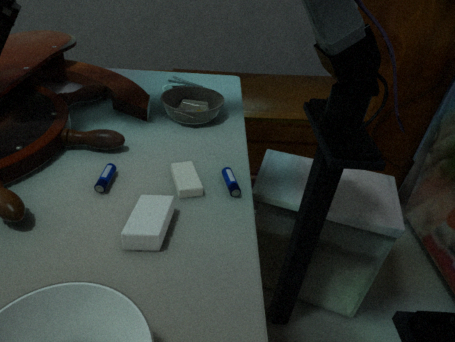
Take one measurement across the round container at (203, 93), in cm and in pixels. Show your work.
Physical span ≈ 9.8 cm
Opposite edges: (163, 105), (222, 105)
Apparent span = 222 - 163 = 59 px
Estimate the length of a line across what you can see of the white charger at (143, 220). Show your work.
Physical span ≈ 4.4 cm
Opposite edges: (130, 216), (167, 229)
Apparent span = √((167 - 130)² + (229 - 216)²) = 39 px
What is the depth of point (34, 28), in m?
1.600
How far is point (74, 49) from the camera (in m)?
1.645
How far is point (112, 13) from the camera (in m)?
1.544
